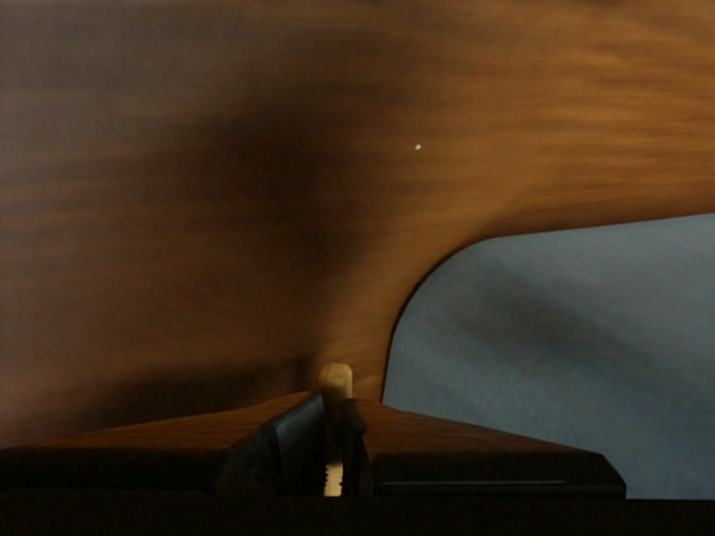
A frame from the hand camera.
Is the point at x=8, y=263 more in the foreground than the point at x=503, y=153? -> Yes
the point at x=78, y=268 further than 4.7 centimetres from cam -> Yes
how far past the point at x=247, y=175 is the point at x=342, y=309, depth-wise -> 2.8 centimetres
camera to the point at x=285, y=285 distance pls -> 13.3 centimetres
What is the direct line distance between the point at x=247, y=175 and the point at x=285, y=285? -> 3.0 centimetres
